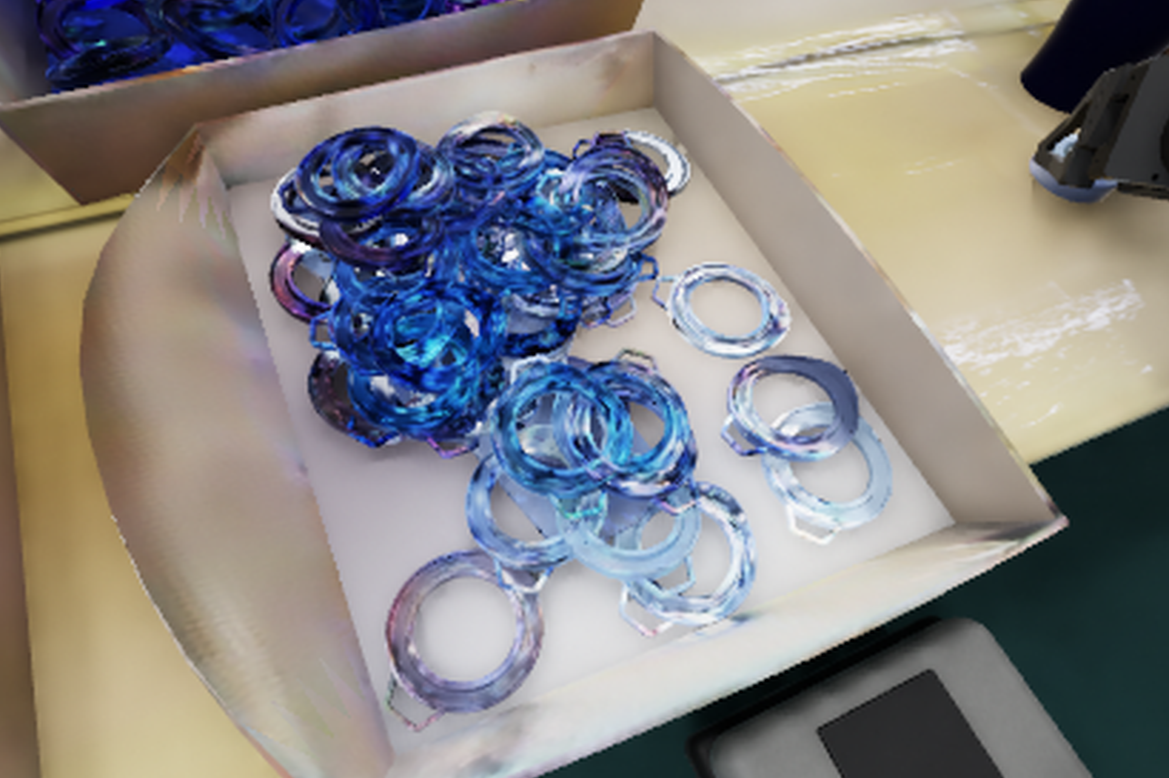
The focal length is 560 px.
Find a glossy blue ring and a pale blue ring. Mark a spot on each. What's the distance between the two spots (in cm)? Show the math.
Glossy blue ring: at (483, 309), depth: about 30.8 cm
Pale blue ring: at (776, 468), depth: about 29.9 cm
Gap across the image: about 18.1 cm
Depth gap = 30.8 - 29.9 = 0.9 cm
Straight-line distance = sqrt(gap across the image^2 + depth gap^2) = sqrt(18.1^2 + 0.9^2) = 18.1 cm
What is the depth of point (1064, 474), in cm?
118.2
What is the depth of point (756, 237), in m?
0.372
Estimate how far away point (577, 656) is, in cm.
25.5
